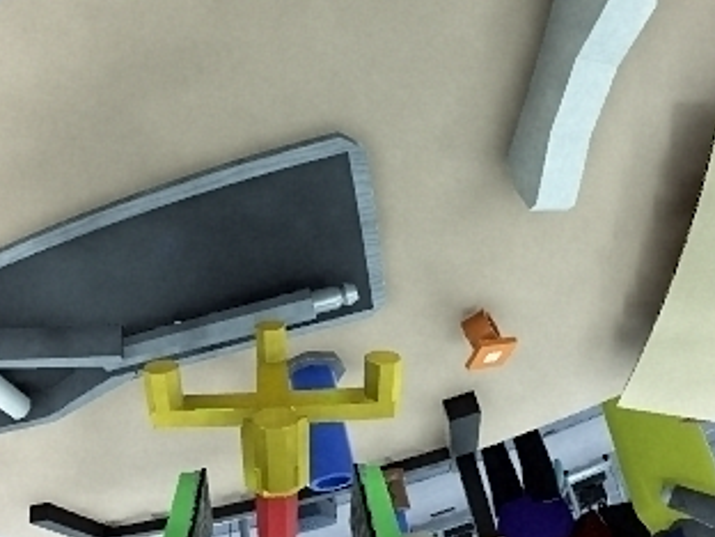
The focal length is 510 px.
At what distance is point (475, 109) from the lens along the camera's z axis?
0.724 feet

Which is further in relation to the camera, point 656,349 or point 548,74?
point 656,349

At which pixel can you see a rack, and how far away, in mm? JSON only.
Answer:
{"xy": [461, 434], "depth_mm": 455}

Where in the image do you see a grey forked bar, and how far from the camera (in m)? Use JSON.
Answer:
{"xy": [122, 356], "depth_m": 0.246}

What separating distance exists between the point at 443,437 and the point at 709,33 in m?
0.44

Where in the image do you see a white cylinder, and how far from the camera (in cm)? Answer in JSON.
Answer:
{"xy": [10, 402], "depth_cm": 25.5}

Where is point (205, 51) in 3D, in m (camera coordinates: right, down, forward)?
(-0.052, -0.082, 0.170)

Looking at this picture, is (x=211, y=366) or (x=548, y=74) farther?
(x=211, y=366)

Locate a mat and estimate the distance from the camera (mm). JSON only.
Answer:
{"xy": [225, 260], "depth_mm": 244}

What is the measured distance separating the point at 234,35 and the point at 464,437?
40.8 centimetres

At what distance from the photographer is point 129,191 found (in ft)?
0.67

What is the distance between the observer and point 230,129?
0.20 m

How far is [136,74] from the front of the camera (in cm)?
16.8

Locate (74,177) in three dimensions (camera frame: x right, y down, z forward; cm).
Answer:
(-11.8, -4.2, 19.0)

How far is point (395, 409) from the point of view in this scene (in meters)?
0.17

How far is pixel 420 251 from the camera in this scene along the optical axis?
284mm

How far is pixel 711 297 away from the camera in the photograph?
302 mm

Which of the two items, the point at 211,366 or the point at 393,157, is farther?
the point at 211,366

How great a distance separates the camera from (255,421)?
126mm

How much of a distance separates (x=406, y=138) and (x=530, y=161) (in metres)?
0.06

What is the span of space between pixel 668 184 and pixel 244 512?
0.51 meters
